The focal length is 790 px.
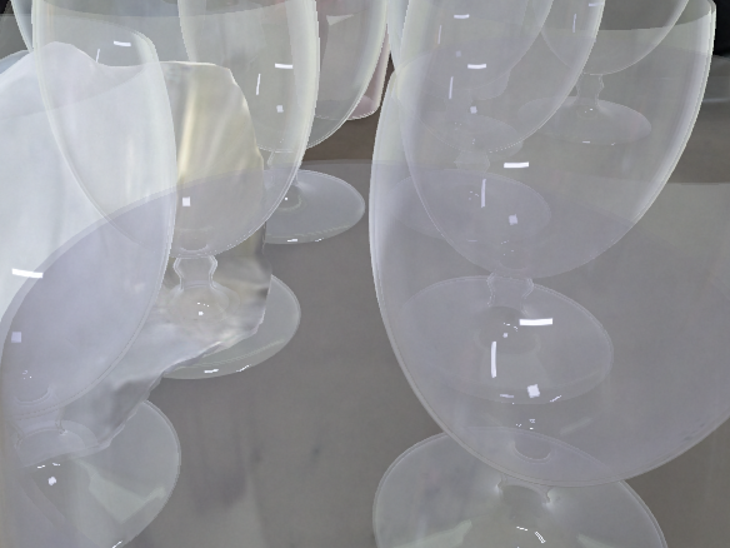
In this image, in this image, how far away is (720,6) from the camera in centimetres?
45.6

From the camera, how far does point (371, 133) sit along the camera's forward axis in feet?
1.32

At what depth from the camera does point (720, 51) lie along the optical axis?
465mm

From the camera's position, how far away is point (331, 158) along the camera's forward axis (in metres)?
0.37
